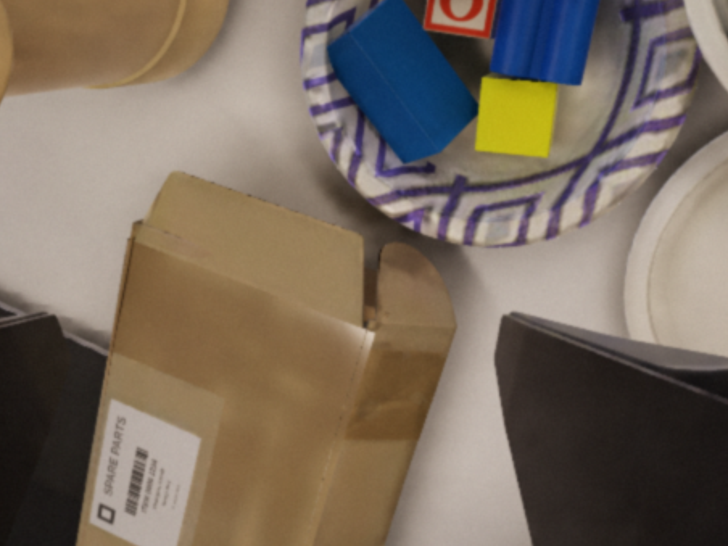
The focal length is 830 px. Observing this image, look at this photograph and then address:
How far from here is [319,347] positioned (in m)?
0.360

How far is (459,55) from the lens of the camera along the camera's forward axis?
357 millimetres

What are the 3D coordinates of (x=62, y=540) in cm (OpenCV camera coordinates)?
(-17.6, 15.6, 48.3)

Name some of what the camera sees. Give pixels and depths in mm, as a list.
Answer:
- yellow cube (519, 107): 326 mm
- blue clover block (541, 47): 315 mm
- long blue block (409, 87): 326 mm
- brown package (301, 453): 377 mm

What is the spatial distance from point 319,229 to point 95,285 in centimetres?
15.6

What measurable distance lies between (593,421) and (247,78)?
0.324 metres

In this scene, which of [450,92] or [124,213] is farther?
[124,213]

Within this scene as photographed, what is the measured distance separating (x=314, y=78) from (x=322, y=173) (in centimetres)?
6.2

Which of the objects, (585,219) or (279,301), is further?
(279,301)

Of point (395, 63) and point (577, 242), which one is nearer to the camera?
point (395, 63)

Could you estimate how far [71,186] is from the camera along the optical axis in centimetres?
42.7

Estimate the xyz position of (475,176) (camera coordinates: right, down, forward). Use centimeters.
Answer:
(4.9, -4.2, 36.4)

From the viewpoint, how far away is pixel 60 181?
0.428m

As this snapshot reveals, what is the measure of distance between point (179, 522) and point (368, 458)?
4.12 inches

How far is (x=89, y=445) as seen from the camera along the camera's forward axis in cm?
45.7

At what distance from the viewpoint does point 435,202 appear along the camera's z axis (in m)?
0.347

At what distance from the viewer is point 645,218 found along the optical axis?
34.3cm

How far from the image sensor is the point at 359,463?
38.1 cm
